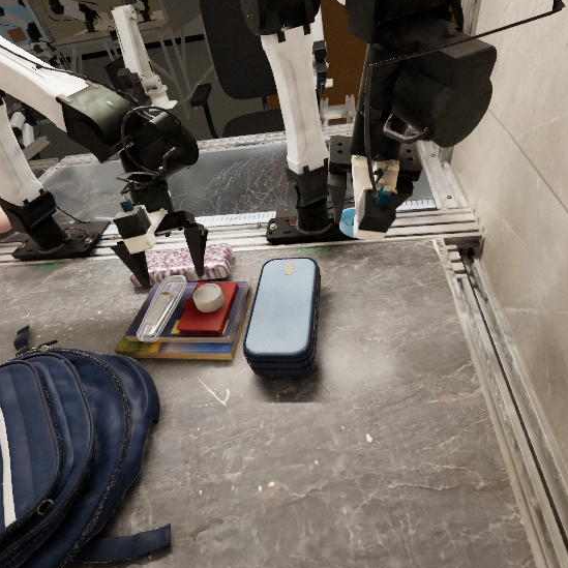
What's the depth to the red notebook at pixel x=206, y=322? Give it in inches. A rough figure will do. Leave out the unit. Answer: 22
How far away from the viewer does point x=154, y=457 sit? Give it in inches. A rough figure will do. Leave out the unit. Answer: 18
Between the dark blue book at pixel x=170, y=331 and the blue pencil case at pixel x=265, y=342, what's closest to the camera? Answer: blue pencil case
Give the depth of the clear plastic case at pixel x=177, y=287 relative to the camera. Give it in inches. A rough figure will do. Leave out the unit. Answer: 24
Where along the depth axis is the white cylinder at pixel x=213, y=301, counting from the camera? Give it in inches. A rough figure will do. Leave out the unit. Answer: 22
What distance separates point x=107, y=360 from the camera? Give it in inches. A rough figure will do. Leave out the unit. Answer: 21
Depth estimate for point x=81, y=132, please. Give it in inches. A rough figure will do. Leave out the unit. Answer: 19
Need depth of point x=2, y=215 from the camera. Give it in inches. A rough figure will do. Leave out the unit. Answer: 36
